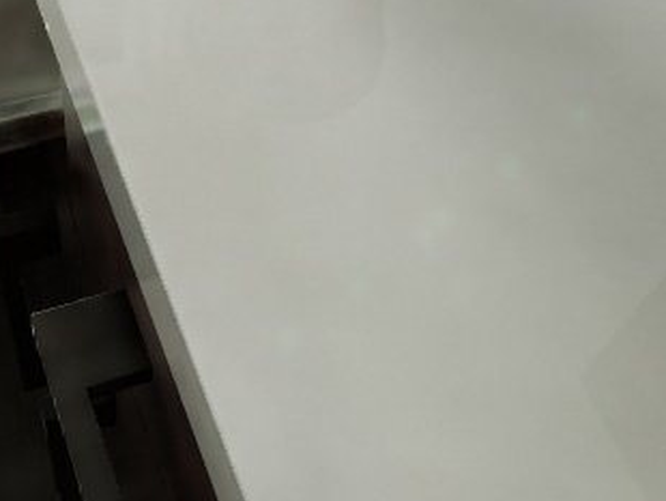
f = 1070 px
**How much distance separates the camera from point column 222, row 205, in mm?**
290

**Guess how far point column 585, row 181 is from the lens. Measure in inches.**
12.3

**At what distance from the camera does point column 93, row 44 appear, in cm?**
31.1

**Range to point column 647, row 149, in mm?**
321

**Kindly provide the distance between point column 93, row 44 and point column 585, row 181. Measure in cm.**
15.0

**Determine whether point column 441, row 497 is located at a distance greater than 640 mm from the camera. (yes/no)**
no

